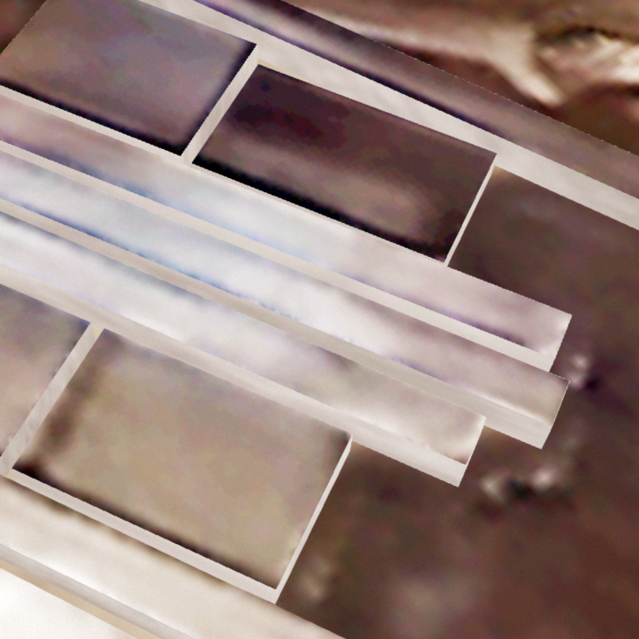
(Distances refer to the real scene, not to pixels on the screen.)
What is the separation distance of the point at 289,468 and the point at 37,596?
71mm

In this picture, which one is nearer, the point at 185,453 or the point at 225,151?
the point at 185,453

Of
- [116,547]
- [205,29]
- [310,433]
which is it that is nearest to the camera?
[116,547]

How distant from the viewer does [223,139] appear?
367 mm

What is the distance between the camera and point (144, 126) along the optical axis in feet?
1.209

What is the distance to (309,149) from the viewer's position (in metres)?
0.367

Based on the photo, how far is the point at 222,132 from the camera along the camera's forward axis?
369 mm

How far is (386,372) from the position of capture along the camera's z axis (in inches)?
13.04

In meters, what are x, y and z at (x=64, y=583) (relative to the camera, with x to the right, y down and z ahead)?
(-0.064, 0.066, 0.293)

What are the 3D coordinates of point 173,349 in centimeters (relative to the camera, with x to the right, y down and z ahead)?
(-4.1, 0.8, 33.0)

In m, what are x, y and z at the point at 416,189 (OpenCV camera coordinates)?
(0.030, -0.040, 0.361)

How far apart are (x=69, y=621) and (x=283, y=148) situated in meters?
0.160

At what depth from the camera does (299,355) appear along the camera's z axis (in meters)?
0.323

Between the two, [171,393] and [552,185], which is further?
[552,185]

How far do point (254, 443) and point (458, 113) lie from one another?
13.2 cm

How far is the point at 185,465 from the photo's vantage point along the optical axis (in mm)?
307

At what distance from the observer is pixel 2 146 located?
362 mm

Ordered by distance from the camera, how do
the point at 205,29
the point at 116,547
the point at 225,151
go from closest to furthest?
the point at 116,547, the point at 225,151, the point at 205,29

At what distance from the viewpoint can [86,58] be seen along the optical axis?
1.255 feet

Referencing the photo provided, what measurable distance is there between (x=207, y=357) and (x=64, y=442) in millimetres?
45

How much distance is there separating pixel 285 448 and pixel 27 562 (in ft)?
0.235

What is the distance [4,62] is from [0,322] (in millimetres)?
99

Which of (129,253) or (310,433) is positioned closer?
(310,433)
